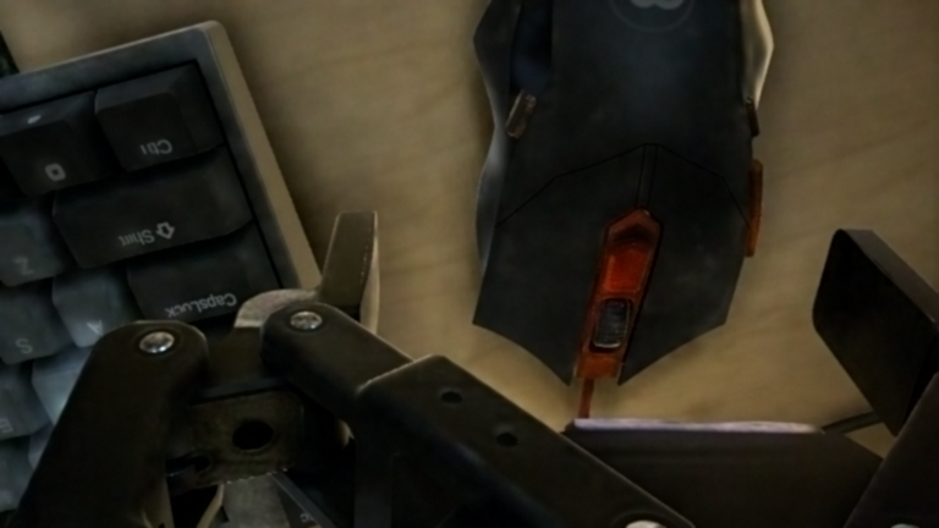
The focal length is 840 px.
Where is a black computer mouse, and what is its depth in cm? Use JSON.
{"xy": [647, 185], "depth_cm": 17.8}
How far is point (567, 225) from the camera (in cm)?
18.6
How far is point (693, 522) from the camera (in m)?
0.086
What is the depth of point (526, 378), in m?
0.247
